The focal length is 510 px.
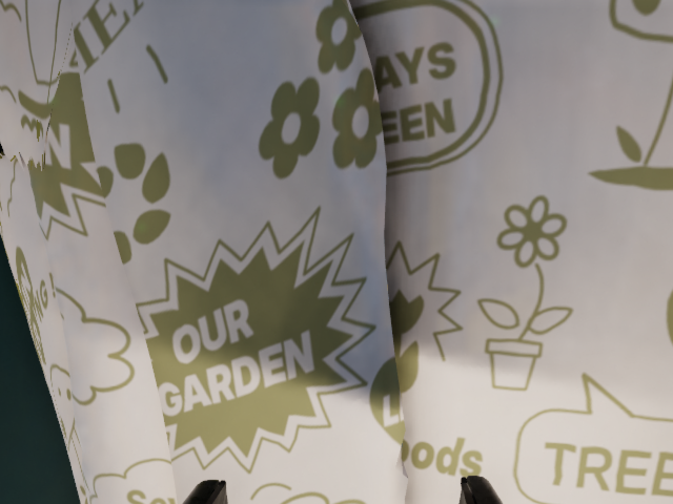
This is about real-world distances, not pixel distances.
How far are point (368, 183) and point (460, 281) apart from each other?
0.03m

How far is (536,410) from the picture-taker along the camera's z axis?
0.12 m

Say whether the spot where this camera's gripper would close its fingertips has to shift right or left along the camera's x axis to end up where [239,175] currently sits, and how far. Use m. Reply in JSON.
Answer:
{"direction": "left", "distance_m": 0.021}

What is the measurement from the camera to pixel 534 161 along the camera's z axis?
10.5 centimetres

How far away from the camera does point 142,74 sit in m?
0.11

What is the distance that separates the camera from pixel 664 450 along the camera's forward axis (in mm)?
117

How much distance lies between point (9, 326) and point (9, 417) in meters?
0.03

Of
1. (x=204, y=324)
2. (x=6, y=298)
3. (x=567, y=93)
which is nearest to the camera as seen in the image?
(x=567, y=93)

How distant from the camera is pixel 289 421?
0.400 ft

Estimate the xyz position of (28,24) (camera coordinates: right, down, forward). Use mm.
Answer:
(-65, -48, 110)

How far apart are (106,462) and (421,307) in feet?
0.30

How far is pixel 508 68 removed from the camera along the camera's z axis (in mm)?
101

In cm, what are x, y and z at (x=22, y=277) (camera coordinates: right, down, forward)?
(-8.2, 0.7, 13.6)

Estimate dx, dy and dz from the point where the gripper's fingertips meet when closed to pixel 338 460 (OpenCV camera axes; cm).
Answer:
(0.0, 0.1, 2.5)

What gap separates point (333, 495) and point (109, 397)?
0.06 m

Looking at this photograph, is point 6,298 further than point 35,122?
Yes

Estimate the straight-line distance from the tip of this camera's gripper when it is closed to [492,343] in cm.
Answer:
5.0

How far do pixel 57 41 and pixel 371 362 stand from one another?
9.6 centimetres

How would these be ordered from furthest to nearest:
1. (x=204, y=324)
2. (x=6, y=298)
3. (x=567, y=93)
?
(x=6, y=298) → (x=204, y=324) → (x=567, y=93)

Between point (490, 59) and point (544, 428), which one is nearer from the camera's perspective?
point (490, 59)

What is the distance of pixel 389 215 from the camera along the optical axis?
0.376 ft

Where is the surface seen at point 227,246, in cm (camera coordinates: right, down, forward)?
(-2.4, -0.1, 11.4)

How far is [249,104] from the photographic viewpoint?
103 mm

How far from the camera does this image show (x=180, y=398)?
5.07 inches

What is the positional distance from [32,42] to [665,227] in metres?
0.14
